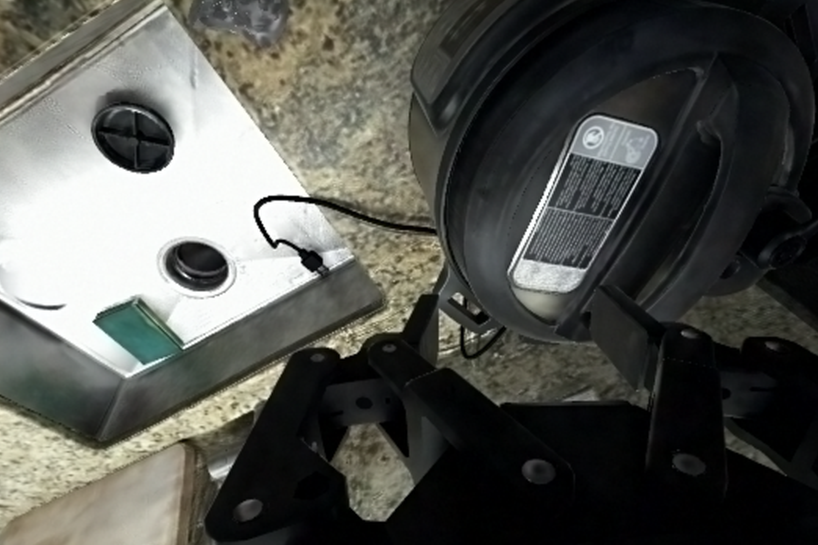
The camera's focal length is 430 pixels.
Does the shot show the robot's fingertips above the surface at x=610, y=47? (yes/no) No.
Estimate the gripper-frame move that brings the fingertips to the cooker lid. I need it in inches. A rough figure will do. I can touch the cooker lid with my fingertips by moving 3 inches right, 1 inch up and 4 inches forward.
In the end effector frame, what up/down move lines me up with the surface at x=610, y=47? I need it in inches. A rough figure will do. The gripper-frame vertical offset from the gripper line to the surface at x=610, y=47 comes out to 4 inches up.
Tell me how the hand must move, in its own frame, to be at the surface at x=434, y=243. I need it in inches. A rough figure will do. In the gripper frame, the offset from the fingertips to the surface at x=434, y=243 is 1 inch left, 3 inches down and 14 inches forward.
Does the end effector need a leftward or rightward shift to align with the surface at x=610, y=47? Relative to the end effector, the surface at x=610, y=47 falls on the right.
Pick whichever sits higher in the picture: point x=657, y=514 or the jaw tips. The jaw tips are higher in the picture.
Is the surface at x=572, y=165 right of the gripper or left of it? To center on the surface at x=572, y=165, the arm must translate right.
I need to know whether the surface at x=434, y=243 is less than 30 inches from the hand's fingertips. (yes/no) yes
